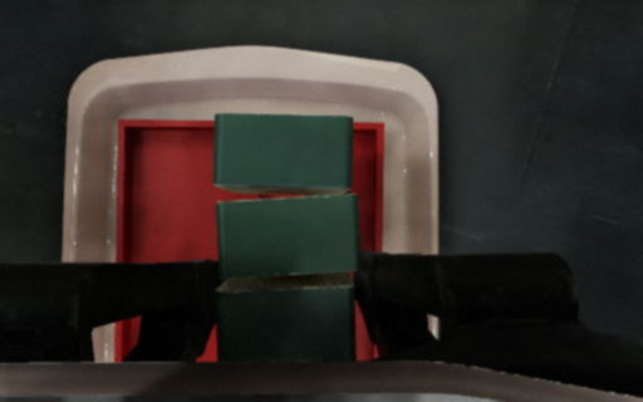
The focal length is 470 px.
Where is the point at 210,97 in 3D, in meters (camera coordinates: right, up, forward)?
(-0.047, 0.044, 0.197)

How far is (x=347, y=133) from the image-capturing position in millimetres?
122

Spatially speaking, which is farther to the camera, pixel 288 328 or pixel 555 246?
pixel 555 246

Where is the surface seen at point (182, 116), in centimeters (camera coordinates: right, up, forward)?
(-5.9, 3.6, 19.8)

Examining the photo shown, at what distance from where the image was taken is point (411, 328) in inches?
4.68

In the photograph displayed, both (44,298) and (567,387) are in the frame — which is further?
(44,298)

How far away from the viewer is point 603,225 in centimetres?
19.8

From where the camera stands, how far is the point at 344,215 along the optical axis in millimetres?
120

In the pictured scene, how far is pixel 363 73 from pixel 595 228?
11.7 centimetres

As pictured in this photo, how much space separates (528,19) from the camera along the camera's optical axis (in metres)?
0.198

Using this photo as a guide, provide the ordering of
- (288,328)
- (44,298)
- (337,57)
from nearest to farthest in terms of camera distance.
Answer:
(44,298), (288,328), (337,57)

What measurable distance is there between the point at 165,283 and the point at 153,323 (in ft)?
0.083

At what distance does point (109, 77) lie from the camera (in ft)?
0.619

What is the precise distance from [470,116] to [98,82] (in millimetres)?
154

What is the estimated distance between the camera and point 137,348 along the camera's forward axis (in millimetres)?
113

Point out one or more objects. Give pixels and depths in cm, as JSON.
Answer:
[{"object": "sushi slice", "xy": [270, 236], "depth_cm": 11.8}]

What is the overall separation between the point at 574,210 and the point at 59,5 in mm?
236

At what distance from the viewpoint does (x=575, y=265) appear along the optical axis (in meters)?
0.198
